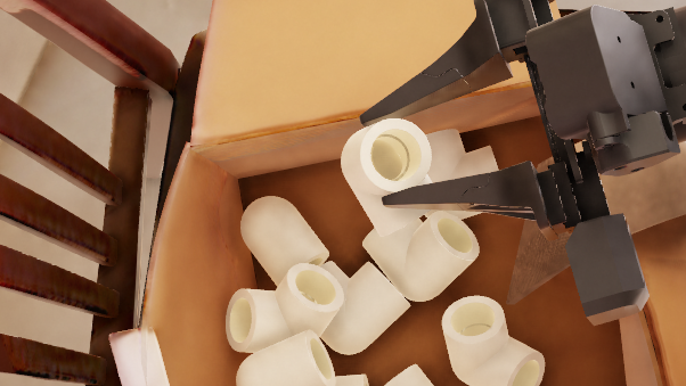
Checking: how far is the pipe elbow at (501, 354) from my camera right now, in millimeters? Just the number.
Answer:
1175
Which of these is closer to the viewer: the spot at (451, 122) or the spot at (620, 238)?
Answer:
spot at (620, 238)
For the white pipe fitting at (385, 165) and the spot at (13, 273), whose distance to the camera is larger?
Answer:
spot at (13, 273)
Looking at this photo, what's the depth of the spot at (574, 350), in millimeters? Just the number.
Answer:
1216
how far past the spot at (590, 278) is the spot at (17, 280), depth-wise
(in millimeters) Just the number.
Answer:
396
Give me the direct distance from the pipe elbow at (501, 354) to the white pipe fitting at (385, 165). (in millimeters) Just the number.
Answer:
181
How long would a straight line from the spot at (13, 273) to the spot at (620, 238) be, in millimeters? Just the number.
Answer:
497
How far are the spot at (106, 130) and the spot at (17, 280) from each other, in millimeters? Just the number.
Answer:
631
